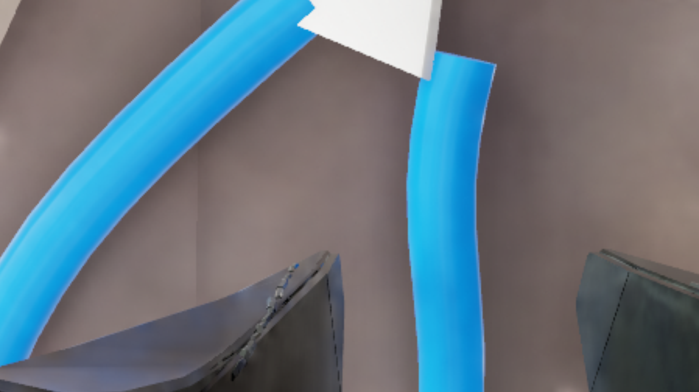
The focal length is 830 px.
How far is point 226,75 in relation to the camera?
0.115m

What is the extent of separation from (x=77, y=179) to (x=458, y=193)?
5.4cm

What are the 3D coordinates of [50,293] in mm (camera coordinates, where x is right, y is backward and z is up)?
(-44, -125, -14)

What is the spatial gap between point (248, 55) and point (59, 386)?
0.081 m

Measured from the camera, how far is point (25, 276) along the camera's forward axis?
0.402ft

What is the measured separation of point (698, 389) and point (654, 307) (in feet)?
0.039

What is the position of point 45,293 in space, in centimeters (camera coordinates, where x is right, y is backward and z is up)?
(-4.4, -12.5, -1.4)

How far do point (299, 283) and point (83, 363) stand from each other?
33 mm

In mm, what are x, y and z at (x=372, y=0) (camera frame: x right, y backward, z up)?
(3, -112, 26)

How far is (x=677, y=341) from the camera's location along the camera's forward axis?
0.242 ft

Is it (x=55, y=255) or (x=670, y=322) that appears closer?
(x=670, y=322)

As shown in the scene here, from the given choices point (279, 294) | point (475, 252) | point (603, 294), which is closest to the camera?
point (279, 294)

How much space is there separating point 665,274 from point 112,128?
77 millimetres

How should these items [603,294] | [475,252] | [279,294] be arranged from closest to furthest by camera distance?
1. [279,294]
2. [603,294]
3. [475,252]

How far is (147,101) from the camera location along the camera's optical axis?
11.7 centimetres

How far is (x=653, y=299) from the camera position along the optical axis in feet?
0.263

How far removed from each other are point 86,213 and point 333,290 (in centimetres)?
4.3

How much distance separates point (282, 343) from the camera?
0.215 feet

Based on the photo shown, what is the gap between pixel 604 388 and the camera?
98 millimetres

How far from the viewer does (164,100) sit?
4.57 inches

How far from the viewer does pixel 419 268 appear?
0.394 feet

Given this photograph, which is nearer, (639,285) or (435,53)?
(639,285)
